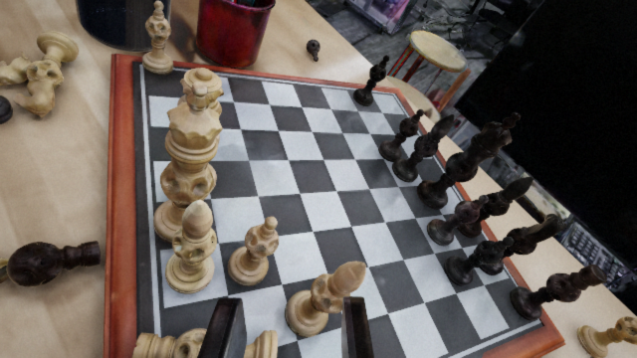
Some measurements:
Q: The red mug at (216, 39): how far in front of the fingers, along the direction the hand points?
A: Approximately 0.335 meters
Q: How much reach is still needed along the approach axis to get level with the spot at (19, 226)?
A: Approximately 0.104 meters
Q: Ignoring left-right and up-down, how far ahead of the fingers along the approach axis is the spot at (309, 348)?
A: Approximately 0.065 meters
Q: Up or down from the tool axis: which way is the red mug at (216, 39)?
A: Up
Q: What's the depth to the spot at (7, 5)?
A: Approximately 0.338 meters
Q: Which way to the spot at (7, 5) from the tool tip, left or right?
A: Left
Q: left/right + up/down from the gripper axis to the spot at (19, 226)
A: Left: 0.193 meters, then down: 0.042 meters
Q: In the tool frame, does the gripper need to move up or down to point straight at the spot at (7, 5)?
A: Up
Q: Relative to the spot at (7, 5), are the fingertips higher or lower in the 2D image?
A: Lower
